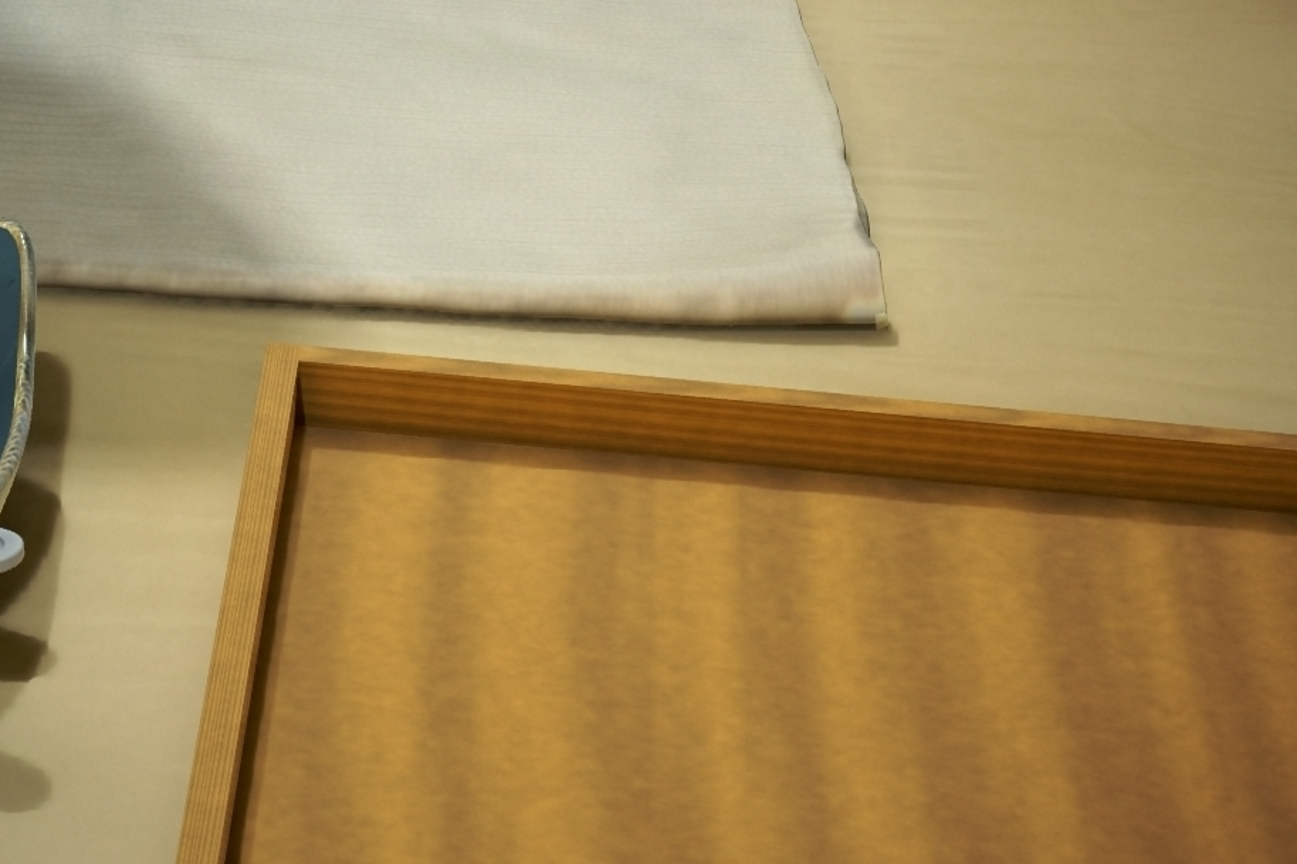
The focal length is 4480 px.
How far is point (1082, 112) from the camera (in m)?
1.266
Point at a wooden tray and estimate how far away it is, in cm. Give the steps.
Position in the image: (556, 410)
Edge pixels: (789, 469), (797, 390)
Apparent size = √((797 − 789)² + (469 − 390)²) = 79 px
True size ≈ 1.9 cm
Depth = focal length × true size ÷ apparent size = 4480 × 1.9 ÷ 79 = 107.7 cm
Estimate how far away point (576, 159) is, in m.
1.185
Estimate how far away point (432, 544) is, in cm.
100.3
